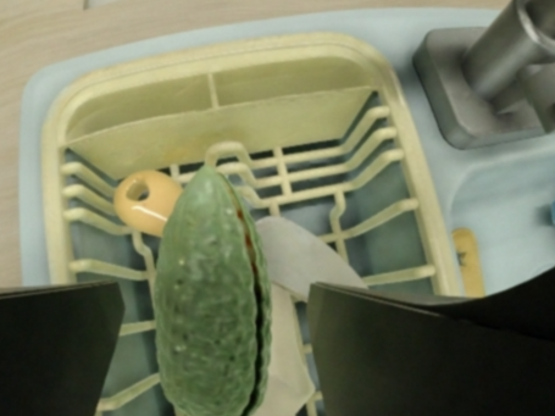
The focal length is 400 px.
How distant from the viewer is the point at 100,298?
8.7cm

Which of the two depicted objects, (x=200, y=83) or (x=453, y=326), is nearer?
(x=453, y=326)

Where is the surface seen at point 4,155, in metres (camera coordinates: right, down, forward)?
(-0.185, -0.036, 0.225)

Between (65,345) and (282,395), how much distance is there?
108 mm

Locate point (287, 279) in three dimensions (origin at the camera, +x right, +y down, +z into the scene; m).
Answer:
(0.004, 0.029, 0.160)

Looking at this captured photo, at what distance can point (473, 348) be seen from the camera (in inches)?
1.31

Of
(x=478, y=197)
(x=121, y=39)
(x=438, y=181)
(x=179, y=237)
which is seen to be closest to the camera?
(x=179, y=237)

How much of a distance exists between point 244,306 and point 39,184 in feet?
0.305

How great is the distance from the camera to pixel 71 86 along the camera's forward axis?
139mm

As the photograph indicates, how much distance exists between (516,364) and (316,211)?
18.2 centimetres

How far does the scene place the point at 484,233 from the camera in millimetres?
209

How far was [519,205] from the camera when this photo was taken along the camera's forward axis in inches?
8.43

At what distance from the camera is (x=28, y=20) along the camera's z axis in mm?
250

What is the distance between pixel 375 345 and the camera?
58 mm

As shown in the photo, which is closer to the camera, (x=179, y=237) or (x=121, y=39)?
(x=179, y=237)

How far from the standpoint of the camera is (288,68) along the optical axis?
154mm

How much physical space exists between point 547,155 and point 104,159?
20.2cm
